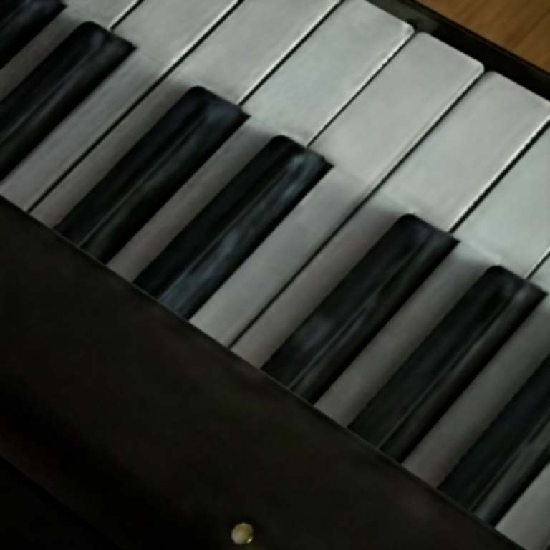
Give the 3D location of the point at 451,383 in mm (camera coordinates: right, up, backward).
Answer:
(42, -26, -460)

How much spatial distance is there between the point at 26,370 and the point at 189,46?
20.3 centimetres

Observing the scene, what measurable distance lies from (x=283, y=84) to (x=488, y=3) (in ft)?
3.40

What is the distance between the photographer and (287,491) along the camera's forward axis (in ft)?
1.07

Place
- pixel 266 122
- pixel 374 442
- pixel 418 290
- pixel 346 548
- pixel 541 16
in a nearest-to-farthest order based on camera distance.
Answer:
pixel 346 548
pixel 374 442
pixel 418 290
pixel 266 122
pixel 541 16

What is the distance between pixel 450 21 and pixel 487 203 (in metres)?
0.09

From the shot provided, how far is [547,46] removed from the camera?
149.9 cm

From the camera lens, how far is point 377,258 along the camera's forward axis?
0.47m

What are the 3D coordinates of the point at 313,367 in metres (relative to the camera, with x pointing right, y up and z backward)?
(0.009, -0.022, -0.462)

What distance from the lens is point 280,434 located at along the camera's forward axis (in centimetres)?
33.0

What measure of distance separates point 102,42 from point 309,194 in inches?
2.91

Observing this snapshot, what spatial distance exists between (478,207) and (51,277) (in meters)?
0.17

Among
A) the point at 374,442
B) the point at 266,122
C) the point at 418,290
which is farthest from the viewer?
the point at 266,122

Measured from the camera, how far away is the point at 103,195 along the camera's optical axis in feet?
1.63

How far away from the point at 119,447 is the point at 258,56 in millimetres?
212

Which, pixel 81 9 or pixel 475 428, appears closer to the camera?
pixel 475 428

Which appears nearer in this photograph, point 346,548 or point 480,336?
point 346,548

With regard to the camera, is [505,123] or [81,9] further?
[81,9]

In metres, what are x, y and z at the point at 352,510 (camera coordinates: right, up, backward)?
(0.013, -0.039, -0.321)

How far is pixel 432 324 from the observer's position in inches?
18.69

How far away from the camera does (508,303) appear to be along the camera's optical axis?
46.3cm

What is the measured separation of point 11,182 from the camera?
20.39 inches

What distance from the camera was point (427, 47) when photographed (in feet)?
1.71
